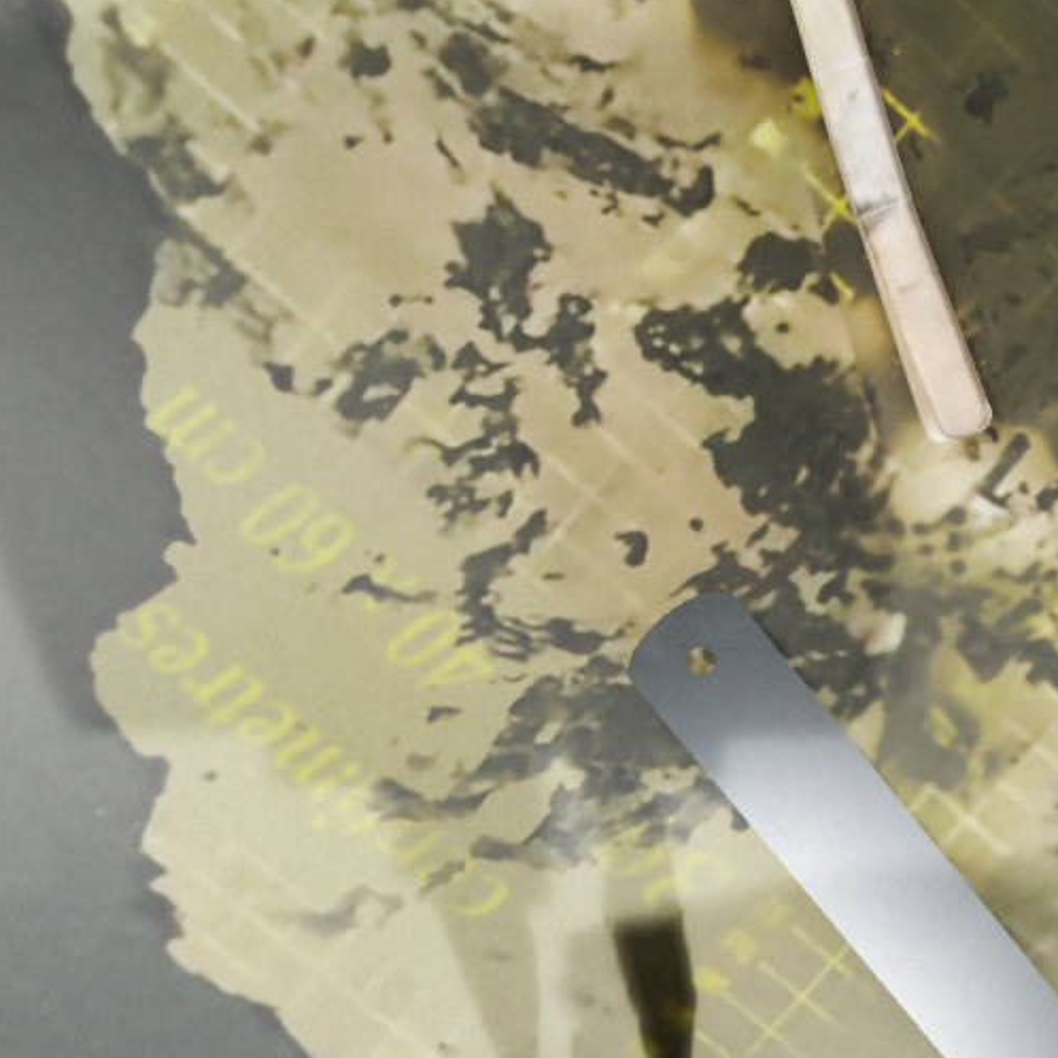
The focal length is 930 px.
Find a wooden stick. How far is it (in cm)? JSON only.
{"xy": [935, 334], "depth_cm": 17.0}
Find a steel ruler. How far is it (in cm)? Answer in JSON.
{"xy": [861, 855], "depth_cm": 18.8}
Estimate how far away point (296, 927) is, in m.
0.191
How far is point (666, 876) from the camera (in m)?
0.190
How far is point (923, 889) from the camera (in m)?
0.189
